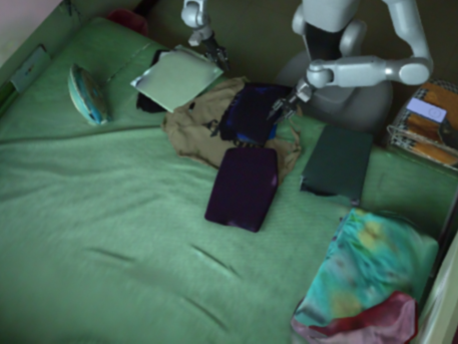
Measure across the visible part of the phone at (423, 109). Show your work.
Real size ≈ 15.9 cm
Endpoints: (409, 103), (444, 118)
Size in the image = √((444 - 409)² + (118 - 103)²) = 38 px
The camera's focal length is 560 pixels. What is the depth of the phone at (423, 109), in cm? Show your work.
Depth = focal length · real size / size in the image = 560 · 15.9 / 38 = 234.3 cm
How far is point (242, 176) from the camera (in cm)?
225.7
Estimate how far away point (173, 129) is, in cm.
241.7
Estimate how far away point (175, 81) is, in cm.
254.2
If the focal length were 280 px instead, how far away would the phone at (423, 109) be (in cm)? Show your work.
Depth = focal length · real size / size in the image = 280 · 15.9 / 38 = 117.2 cm
